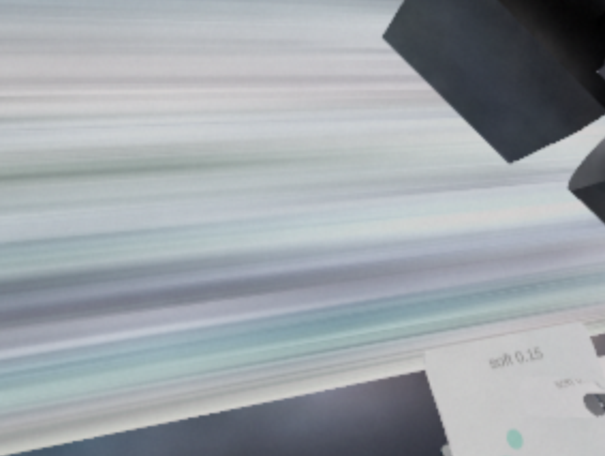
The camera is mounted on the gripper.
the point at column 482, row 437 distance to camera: 19.0 cm
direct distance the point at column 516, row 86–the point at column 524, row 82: 0.2 cm
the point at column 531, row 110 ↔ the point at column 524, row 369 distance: 11.8 cm
